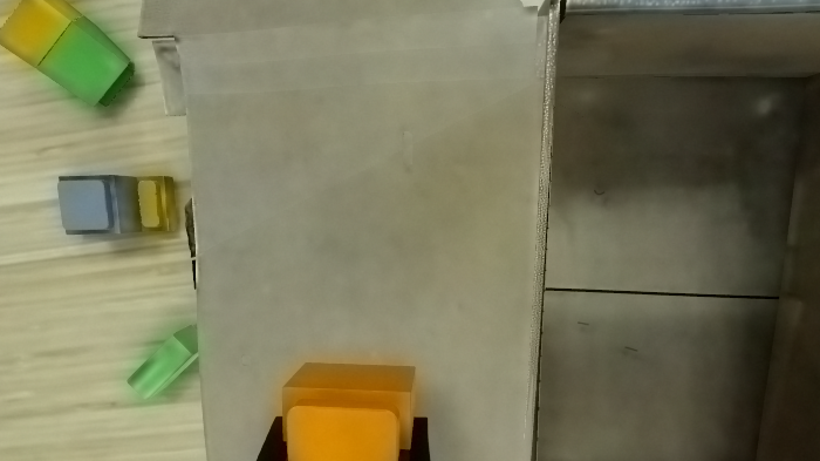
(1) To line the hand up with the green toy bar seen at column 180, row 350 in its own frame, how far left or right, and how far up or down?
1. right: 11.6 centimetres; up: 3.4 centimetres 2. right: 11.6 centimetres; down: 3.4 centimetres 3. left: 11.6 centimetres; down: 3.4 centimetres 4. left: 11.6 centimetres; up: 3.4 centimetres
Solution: 3.
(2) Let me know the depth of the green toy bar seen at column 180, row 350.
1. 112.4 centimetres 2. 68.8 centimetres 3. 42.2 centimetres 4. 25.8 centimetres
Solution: 4.
